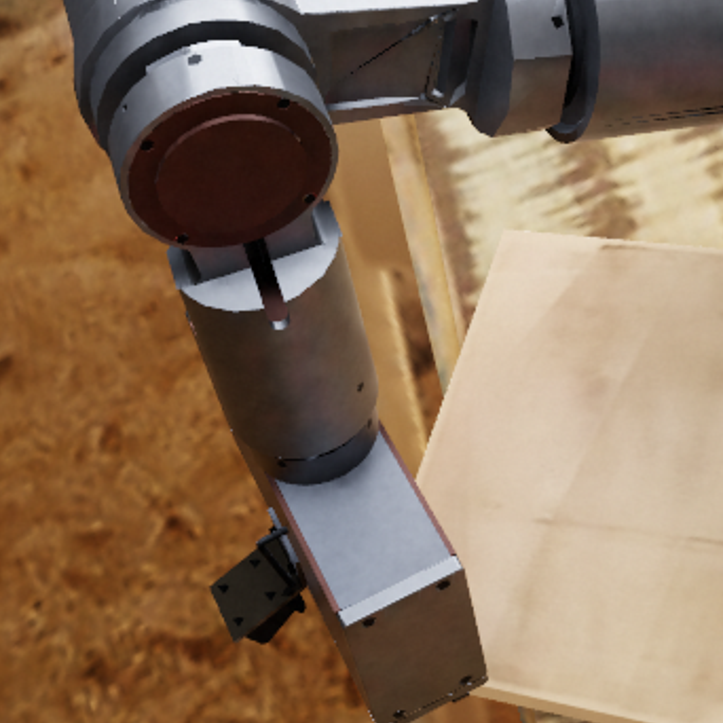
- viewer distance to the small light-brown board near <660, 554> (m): 0.670
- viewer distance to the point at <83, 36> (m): 0.473
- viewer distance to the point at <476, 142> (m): 0.844
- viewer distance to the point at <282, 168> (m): 0.464
